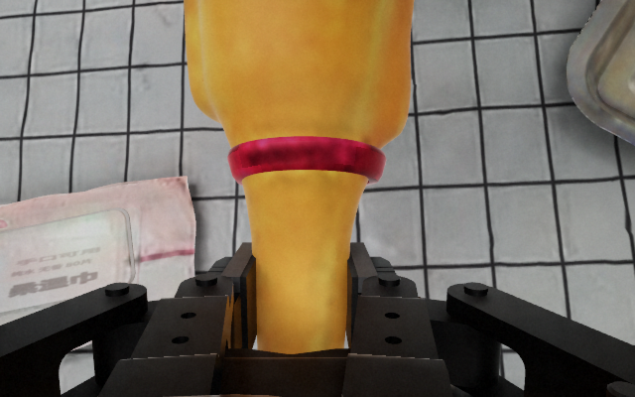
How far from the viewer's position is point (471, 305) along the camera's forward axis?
96 mm

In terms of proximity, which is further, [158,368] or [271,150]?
[271,150]

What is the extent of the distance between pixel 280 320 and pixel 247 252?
0.077 feet

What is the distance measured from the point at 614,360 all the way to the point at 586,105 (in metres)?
0.22

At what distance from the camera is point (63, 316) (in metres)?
0.09

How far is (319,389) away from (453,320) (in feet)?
0.14

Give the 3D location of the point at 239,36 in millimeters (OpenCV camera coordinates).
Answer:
(-19, -40, 117)

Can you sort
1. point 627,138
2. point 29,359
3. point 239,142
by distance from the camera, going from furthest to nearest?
point 627,138, point 239,142, point 29,359

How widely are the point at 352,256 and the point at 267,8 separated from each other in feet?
0.23

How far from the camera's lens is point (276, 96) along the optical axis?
4.64 inches

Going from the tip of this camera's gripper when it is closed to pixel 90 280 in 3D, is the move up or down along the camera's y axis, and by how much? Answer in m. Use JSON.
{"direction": "down", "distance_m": 0.023}

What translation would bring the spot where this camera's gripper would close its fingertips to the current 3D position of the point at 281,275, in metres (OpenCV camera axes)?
(-0.005, -0.005, -0.023)

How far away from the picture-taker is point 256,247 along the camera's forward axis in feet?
0.43

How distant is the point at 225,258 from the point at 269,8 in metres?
0.07

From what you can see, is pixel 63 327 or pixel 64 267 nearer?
pixel 63 327

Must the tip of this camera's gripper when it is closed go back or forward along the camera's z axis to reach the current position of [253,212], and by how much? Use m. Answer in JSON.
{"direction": "back", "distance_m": 0.019}

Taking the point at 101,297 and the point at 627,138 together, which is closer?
the point at 101,297

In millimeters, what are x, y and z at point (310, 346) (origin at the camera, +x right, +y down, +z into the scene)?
(-2, 38, 121)

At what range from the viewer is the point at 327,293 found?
0.12 metres

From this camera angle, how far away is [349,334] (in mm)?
123

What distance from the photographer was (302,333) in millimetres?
121

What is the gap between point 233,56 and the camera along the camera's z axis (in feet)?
0.39

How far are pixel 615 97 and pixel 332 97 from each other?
23.1 cm

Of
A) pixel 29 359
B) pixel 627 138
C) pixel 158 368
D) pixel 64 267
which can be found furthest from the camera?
pixel 64 267

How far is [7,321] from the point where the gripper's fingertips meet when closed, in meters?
0.23

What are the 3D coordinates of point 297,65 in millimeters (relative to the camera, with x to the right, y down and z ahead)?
(-5, -32, 116)

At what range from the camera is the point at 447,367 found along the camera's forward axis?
0.10 metres
